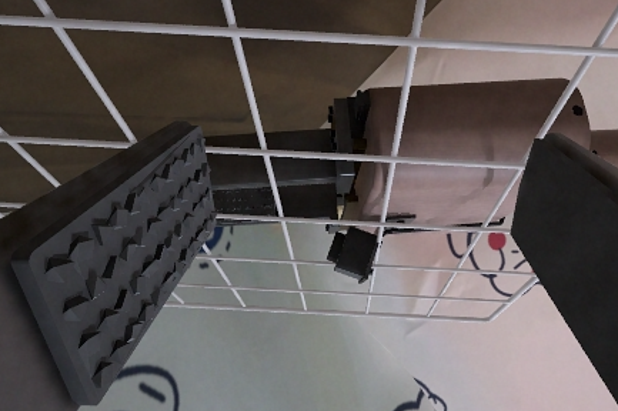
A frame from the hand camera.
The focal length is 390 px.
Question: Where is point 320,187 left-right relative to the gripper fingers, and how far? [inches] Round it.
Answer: Close to 1 in to the left.

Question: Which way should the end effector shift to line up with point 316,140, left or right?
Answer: That's left.

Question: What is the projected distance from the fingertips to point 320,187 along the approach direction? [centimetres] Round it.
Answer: Approximately 16 cm.

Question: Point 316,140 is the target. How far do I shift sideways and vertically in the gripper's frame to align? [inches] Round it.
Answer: Move the gripper 1 in to the left and 1 in down.

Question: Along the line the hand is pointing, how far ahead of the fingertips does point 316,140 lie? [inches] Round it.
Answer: 4 in forward.

